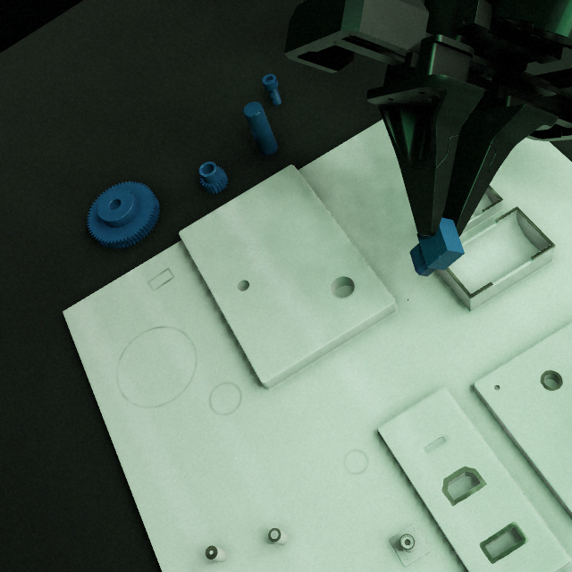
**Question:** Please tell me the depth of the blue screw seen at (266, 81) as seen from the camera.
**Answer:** About 55.7 cm.

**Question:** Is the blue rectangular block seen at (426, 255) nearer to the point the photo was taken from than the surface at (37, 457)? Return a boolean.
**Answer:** True

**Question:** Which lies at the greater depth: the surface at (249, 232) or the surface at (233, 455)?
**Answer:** The surface at (249, 232).

